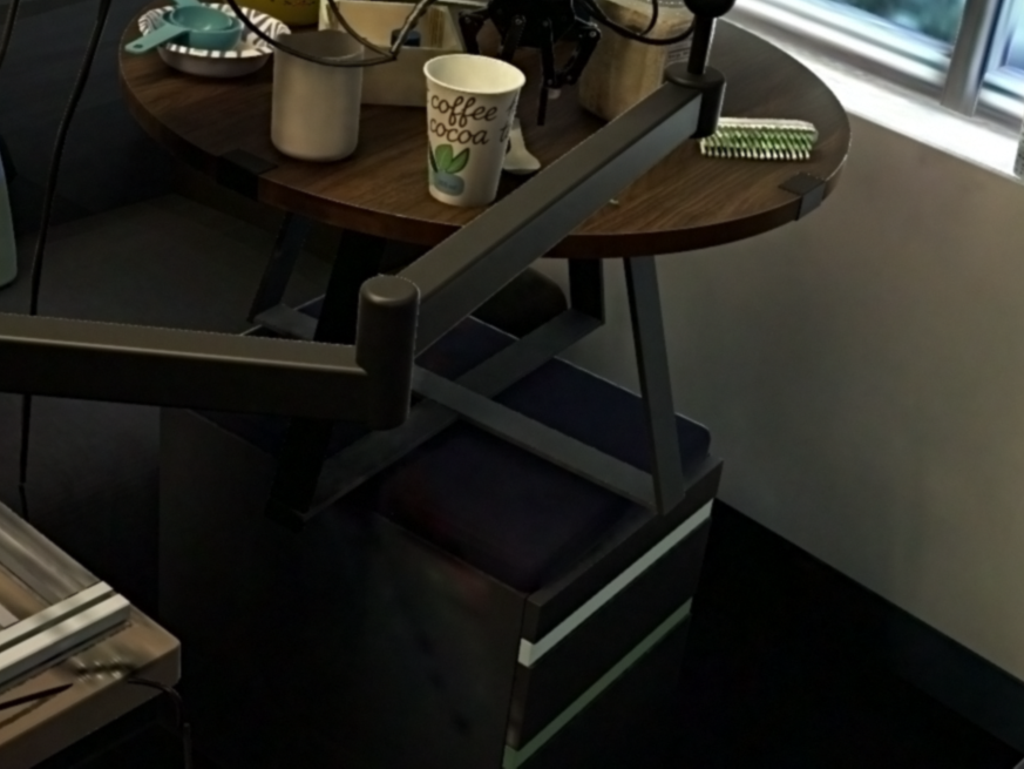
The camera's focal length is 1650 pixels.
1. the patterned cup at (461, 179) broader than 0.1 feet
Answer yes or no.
yes
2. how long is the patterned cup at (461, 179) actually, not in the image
approx. 0.4 feet
